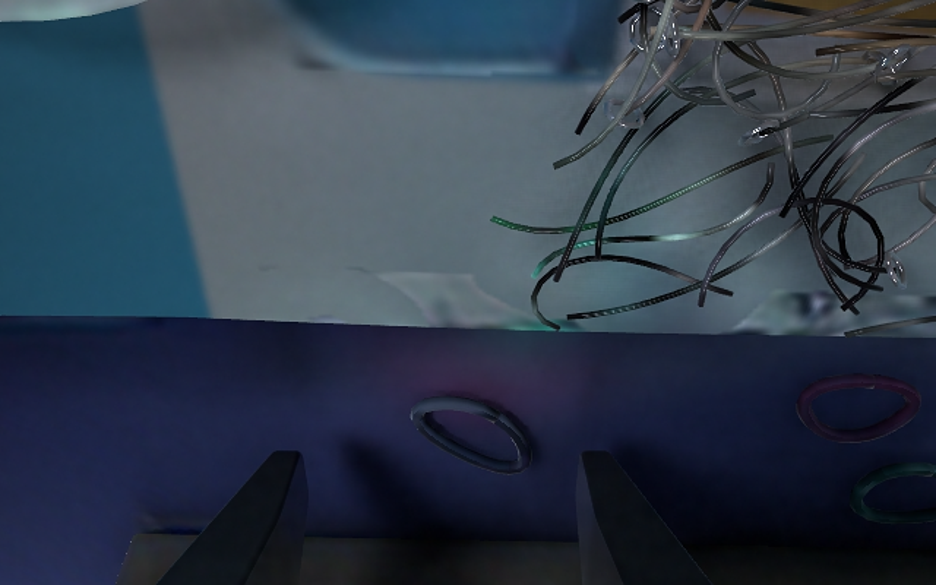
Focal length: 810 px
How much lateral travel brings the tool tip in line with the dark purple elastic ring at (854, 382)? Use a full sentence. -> Taken left-right from the claw, the dark purple elastic ring at (854, 382) is located 6.0 centimeters to the right.
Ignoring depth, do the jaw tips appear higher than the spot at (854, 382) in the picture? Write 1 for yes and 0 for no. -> 0.
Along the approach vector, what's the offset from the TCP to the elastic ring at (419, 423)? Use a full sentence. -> Ignoring sideways offset, the elastic ring at (419, 423) is ahead of the fingertips along the gripper's pointing direction by 0.7 centimeters.
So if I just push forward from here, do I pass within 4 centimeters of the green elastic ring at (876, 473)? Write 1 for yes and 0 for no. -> 0
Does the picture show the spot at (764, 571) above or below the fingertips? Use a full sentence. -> The spot at (764, 571) appears below the fingertips in the picture.
